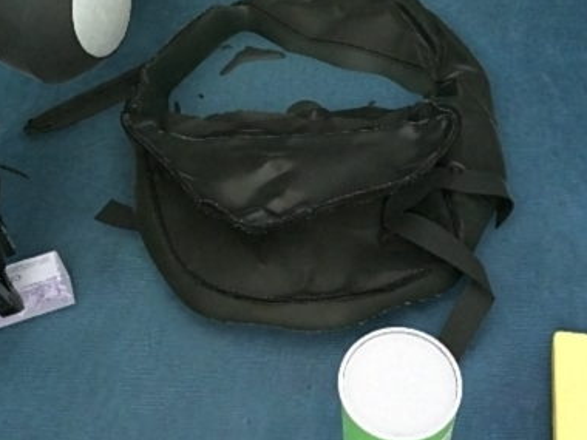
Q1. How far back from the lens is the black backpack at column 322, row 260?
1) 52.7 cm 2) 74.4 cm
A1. 2) 74.4 cm

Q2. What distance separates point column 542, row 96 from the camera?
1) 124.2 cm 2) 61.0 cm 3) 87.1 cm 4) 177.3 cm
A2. 3) 87.1 cm

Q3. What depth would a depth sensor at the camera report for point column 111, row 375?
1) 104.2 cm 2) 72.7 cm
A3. 2) 72.7 cm

